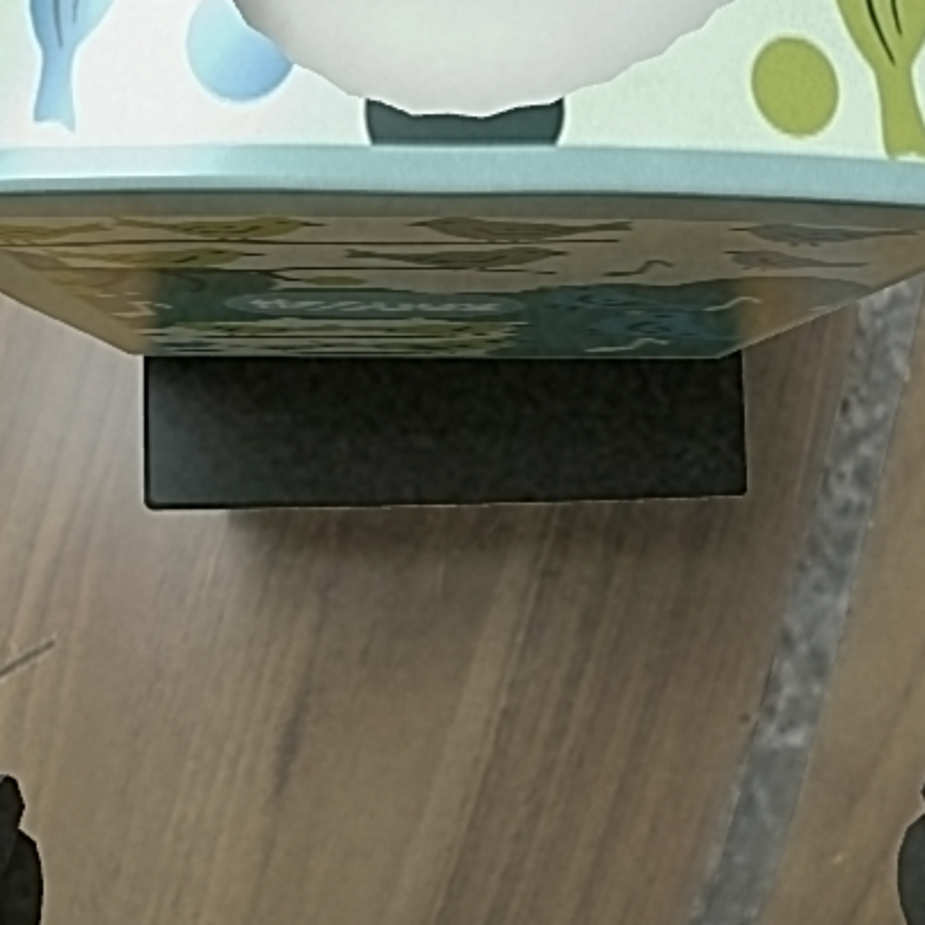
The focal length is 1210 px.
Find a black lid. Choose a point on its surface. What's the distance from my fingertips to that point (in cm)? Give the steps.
Where the fingertips would meet: pixel (482, 824), depth ≈ 9.5 cm
Black lid: pixel (419, 423), depth ≈ 22.3 cm
Forward = object depth − fingertip depth = 22.3 − 9.5 = 12.8 cm
Right of the fingertips ≈ -0.3 cm
Down from the fingertips ≈ -3.0 cm
Distance = √(forward² + right² + down²) = √(12.8² + (-0.3)² + (-3.0)²) = 13.2 cm
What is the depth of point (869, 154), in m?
0.096
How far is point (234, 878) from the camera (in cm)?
29.5
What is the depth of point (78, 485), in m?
0.304
